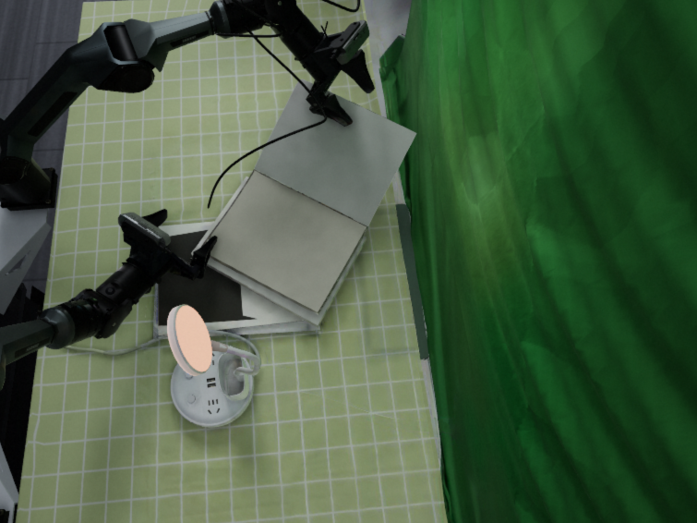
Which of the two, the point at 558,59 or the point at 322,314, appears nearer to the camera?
the point at 558,59

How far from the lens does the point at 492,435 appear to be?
694mm

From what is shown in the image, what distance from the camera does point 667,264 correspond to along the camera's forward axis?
1.148 ft

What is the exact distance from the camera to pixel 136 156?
3.381ft

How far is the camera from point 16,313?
139.5 cm

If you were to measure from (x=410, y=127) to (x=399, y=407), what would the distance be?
0.526 metres

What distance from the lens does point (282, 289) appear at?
0.913 m

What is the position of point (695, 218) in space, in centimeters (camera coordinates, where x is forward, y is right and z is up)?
(33.7, 20.6, 2.6)

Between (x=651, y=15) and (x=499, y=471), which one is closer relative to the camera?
(x=651, y=15)

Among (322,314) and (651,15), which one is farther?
(322,314)

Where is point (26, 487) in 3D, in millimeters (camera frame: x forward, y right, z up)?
(807, -509, -355)

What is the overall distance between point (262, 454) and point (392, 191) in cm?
52.9

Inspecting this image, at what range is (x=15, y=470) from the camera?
54.74 inches

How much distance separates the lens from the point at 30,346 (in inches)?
24.72

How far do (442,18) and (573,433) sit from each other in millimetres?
575

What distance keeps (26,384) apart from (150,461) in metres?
0.878

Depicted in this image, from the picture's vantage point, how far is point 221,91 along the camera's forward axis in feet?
3.609
